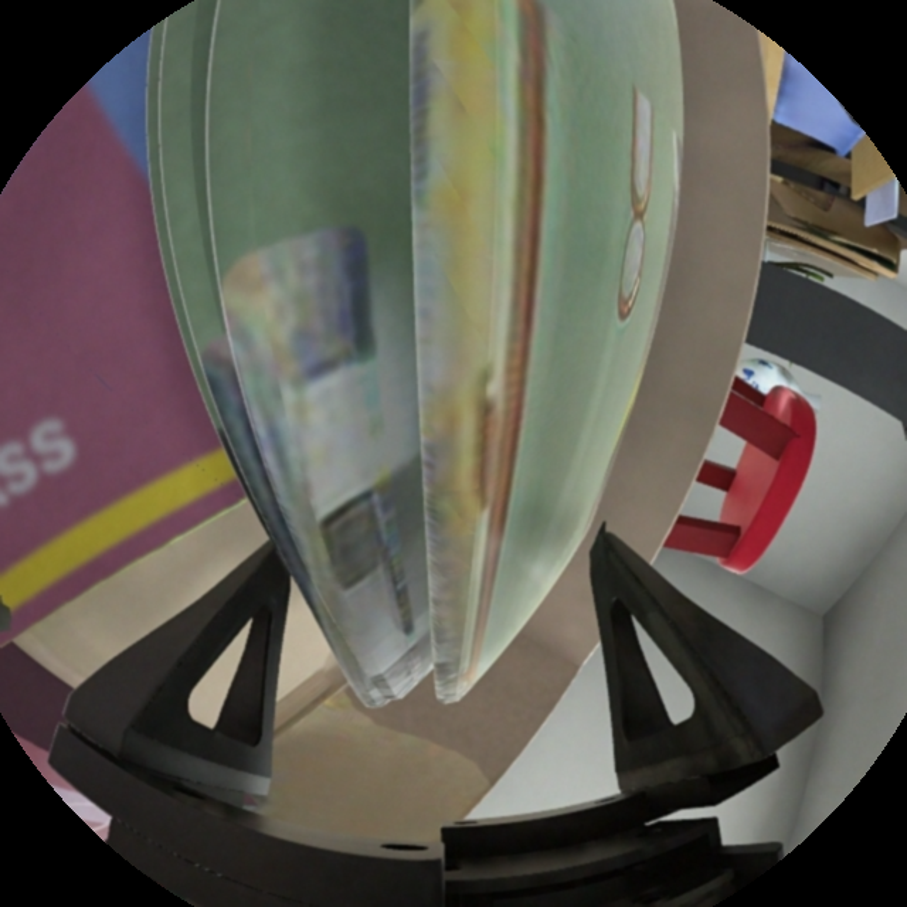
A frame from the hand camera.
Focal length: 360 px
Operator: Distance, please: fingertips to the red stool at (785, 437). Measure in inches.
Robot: 16 in.
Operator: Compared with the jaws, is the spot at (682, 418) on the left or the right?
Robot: Right.
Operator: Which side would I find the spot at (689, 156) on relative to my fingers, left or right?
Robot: Right.
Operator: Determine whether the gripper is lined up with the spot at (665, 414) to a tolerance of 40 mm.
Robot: No.
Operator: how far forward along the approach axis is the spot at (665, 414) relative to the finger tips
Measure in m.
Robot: 0.03 m.
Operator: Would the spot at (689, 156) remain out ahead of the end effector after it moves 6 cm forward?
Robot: No.
